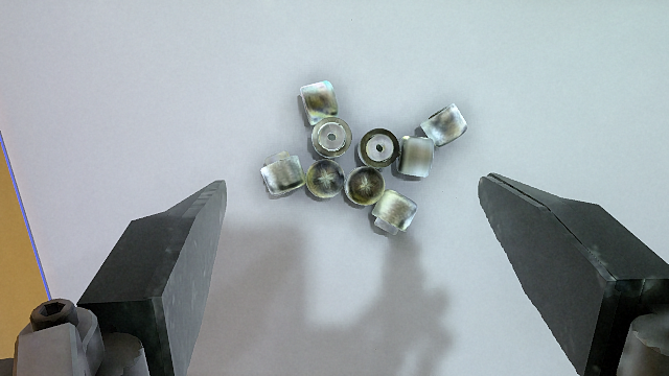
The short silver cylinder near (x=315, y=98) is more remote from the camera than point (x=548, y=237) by 0.089 meters.
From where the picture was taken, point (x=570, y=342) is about 0.091 meters away.
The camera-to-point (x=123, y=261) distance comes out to 0.085 meters.
